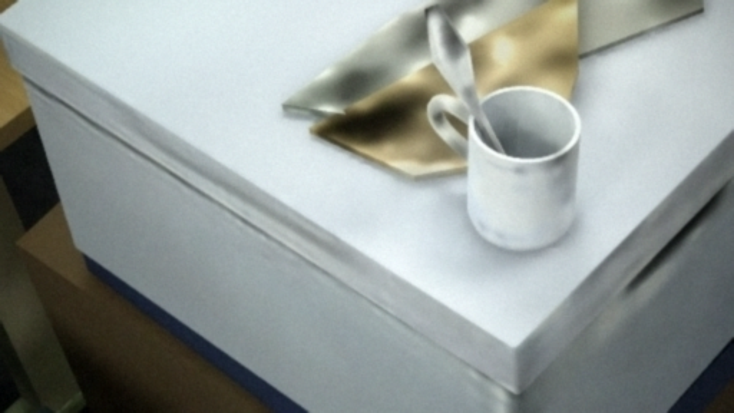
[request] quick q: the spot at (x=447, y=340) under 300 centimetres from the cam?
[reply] yes
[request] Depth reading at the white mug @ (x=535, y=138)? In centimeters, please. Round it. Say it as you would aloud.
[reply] one hundred twenty-three centimetres
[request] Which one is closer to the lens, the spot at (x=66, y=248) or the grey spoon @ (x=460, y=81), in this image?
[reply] the grey spoon @ (x=460, y=81)
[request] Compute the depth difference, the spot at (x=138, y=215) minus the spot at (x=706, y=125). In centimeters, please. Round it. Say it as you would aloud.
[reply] nineteen centimetres
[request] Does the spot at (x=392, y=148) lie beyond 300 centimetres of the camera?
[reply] no
